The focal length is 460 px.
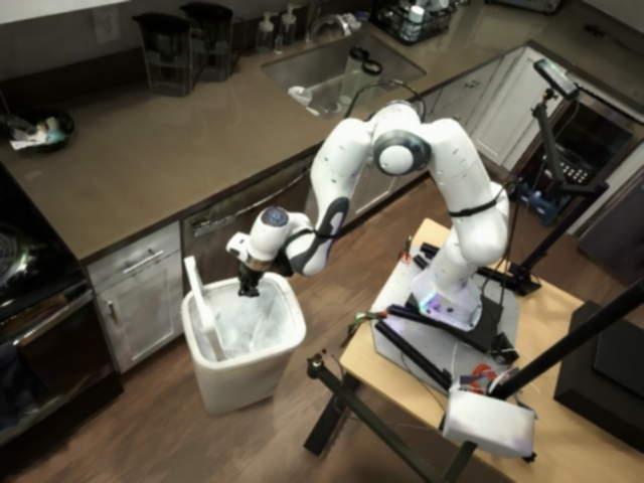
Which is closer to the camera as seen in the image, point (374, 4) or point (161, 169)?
point (161, 169)

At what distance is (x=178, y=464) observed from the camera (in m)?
1.757

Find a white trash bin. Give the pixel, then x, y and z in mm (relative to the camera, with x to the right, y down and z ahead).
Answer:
(239,328), at (-312, 332, 1745)

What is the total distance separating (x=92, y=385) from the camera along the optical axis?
1.658 m

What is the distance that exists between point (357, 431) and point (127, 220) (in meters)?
1.318

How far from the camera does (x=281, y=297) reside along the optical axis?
164.0cm

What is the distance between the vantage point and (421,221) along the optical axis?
2.853 metres

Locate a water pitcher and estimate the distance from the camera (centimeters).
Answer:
[218, 33], 161.7 centimeters

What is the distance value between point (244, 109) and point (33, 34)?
0.673 metres

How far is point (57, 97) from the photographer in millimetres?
1518

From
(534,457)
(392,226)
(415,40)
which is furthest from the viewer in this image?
(392,226)

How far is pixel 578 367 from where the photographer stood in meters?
1.298

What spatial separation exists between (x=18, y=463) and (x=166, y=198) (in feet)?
3.610

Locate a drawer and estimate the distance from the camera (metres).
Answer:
[160,245], 1.414 metres

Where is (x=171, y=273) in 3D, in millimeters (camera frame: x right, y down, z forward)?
(-516, 109, 1570)

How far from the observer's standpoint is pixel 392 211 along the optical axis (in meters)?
2.856

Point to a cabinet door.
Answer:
[148, 299]

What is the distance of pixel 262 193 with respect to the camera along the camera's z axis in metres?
1.652

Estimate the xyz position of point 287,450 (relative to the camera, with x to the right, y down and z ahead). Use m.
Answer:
(-0.142, 0.853, 1.870)

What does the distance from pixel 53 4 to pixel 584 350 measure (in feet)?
5.408

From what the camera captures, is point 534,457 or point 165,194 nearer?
point 534,457
